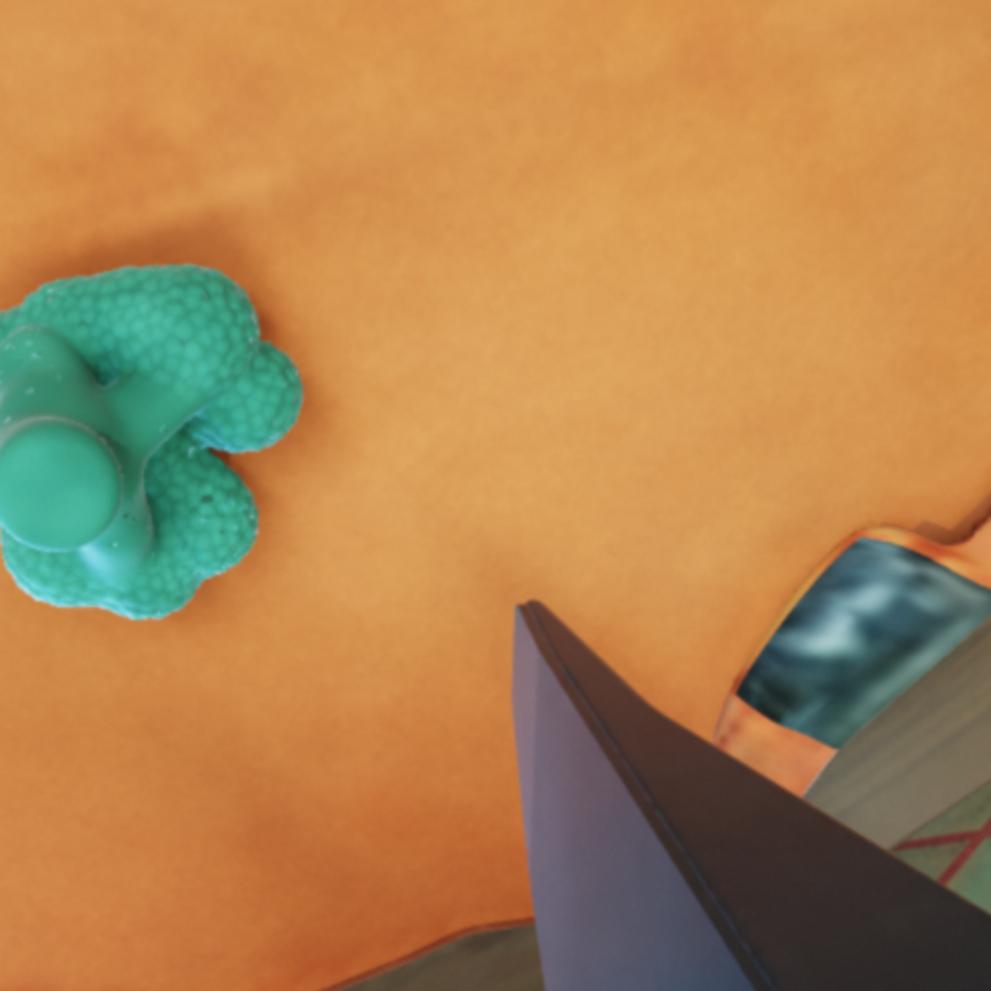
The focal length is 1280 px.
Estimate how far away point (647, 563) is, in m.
0.227
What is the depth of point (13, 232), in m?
0.191
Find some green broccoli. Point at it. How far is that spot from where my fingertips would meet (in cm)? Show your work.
Where the fingertips would meet: pixel (164, 655), depth ≈ 13.6 cm
Green broccoli: pixel (128, 450), depth ≈ 16.9 cm
Forward = object depth − fingertip depth = 16.9 − 13.6 = 3.3 cm
Right of the fingertips ≈ -0.8 cm
Down from the fingertips ≈ -2.2 cm
Total distance = √(forward² + right² + down²) = √(3.3² + (-0.8)² + (-2.2)²) = 4.0 cm
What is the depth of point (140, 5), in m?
0.179
